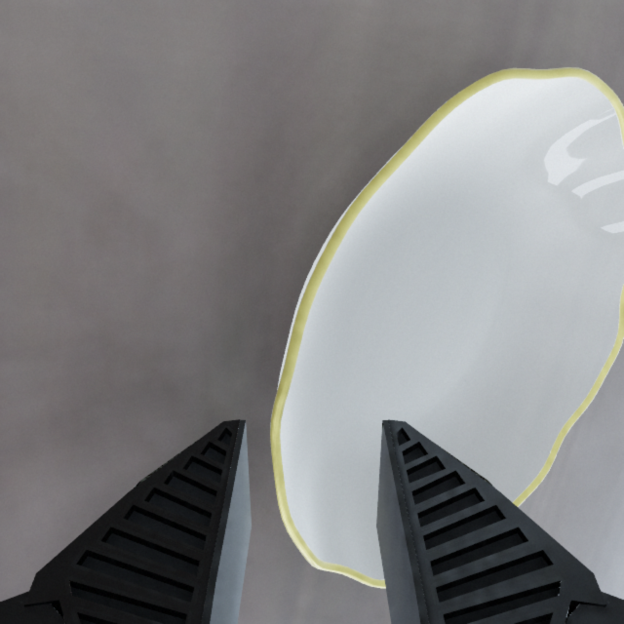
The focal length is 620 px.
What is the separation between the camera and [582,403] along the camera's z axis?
234mm

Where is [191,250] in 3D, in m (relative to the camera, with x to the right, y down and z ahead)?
(-0.027, -0.014, 0.140)

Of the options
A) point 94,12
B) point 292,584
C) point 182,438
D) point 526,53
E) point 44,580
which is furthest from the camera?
point 292,584

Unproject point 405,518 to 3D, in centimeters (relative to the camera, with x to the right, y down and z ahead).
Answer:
(1.5, 3.2, 9.7)

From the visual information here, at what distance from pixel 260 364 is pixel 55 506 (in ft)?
0.194

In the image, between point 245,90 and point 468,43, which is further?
point 468,43

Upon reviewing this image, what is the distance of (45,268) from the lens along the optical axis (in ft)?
0.399

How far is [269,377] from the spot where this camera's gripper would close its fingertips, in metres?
0.048

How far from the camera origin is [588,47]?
0.677 feet

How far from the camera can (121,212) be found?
127 mm

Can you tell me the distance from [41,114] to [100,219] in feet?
0.073

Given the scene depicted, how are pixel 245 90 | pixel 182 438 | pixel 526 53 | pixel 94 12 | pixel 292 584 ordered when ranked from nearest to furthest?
pixel 94 12, pixel 245 90, pixel 182 438, pixel 526 53, pixel 292 584

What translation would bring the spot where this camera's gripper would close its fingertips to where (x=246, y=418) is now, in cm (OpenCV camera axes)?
(-1.8, -0.4, 4.4)

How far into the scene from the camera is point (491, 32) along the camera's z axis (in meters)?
0.176

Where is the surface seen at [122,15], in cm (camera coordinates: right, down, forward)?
(-3.5, -5.4, 11.4)

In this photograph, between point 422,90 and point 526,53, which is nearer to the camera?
point 422,90

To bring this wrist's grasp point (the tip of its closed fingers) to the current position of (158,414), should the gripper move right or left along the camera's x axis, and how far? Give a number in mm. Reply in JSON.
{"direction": "left", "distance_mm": 37}

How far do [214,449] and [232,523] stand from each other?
0.61 inches

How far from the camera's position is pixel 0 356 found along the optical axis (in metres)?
0.122

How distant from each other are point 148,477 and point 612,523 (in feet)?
1.272

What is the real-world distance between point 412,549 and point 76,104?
3.78 inches

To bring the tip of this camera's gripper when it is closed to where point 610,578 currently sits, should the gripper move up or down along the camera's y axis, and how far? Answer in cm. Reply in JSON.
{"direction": "down", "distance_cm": 15.8}

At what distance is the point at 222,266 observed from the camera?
0.147m

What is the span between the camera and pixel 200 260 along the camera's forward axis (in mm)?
143

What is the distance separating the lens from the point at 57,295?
4.92 inches

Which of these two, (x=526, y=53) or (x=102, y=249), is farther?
(x=526, y=53)
